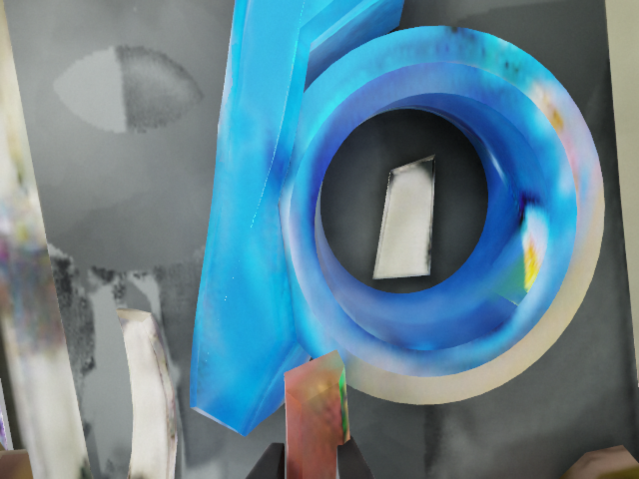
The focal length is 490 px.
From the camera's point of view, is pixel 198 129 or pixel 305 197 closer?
pixel 305 197

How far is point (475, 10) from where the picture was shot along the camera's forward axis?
0.18 m

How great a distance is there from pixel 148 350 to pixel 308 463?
0.12 m

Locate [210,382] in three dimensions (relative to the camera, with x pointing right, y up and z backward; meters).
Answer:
(-0.032, -0.042, -0.144)

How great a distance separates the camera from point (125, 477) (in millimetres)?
206

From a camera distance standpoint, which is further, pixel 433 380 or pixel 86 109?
pixel 86 109

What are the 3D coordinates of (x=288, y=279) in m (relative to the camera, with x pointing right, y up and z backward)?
(-0.009, -0.012, -0.144)

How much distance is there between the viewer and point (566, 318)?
14.4 cm

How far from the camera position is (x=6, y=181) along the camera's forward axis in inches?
7.72

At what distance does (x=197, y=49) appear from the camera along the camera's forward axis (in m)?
0.19

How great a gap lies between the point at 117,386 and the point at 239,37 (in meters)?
0.15

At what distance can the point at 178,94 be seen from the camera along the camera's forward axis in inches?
7.39

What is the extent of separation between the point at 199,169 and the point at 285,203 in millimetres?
63

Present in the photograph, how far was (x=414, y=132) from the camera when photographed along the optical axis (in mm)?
187

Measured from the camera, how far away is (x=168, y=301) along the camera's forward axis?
19.7cm

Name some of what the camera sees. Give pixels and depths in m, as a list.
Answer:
- reddish-pink block (324,415): 0.097 m
- blue tape dispenser (247,289): 0.140 m

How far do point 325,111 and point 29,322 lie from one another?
0.504ft

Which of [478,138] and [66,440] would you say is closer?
[478,138]
